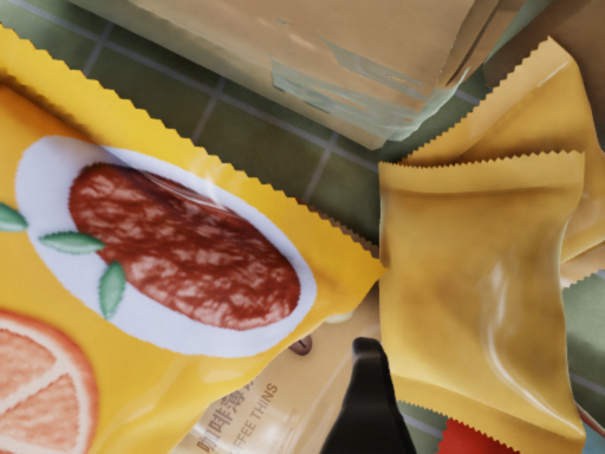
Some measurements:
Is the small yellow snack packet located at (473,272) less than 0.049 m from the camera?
no
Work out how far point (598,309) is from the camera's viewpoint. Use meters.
around 0.177 m
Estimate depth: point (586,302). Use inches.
around 7.0 in
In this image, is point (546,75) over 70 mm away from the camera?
yes
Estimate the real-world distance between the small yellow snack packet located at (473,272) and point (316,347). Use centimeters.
around 6.0 cm
